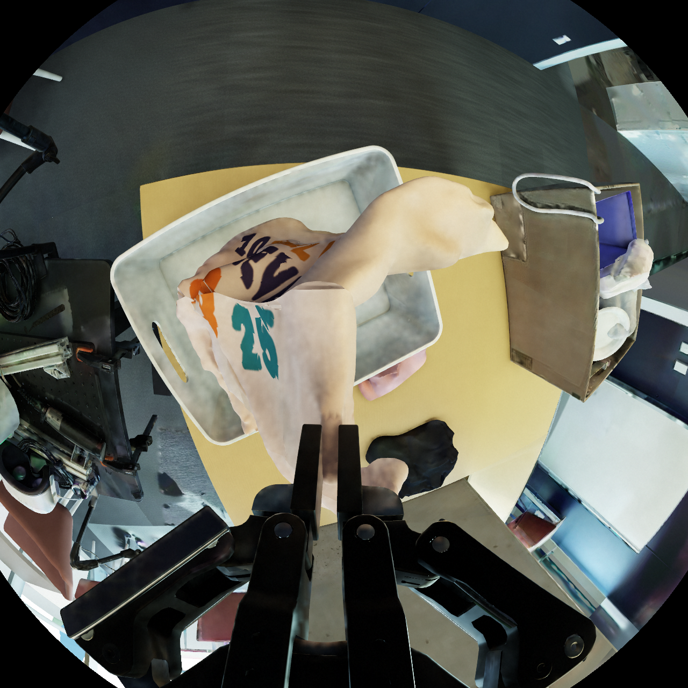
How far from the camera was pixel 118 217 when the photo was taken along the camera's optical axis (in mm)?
856

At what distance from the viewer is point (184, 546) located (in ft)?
0.16

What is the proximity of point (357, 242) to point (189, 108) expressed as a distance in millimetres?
1344

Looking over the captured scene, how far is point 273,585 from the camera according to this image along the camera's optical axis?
1.81 inches

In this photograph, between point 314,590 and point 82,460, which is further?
point 314,590

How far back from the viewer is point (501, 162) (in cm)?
127.7

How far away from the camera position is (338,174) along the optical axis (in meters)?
0.39

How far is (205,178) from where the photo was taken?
37.4 centimetres

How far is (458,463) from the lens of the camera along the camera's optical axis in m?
0.81

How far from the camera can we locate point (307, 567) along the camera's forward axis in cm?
6.4

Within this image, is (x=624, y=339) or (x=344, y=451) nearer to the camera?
(x=344, y=451)

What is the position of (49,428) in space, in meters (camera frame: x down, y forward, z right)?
(0.197, 0.383, -0.690)

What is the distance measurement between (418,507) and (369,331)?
630mm

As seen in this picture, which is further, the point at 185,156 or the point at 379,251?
the point at 185,156

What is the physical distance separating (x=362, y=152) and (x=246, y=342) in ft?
0.90

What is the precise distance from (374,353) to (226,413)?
0.26 meters

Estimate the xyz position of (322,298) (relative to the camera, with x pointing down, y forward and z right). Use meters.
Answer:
(-0.017, 0.104, -0.008)
